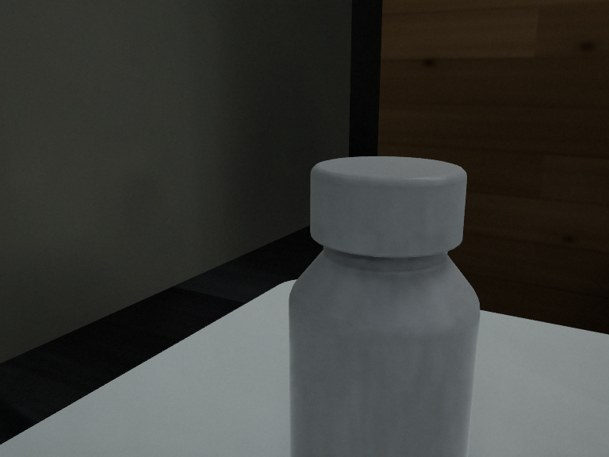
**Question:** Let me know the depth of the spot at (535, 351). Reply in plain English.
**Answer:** The camera's distance to the spot at (535, 351) comes out to 250mm.

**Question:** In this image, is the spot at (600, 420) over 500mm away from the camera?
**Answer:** no

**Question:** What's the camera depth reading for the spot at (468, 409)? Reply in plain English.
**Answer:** Seen from the camera, the spot at (468, 409) lies at a depth of 124mm.

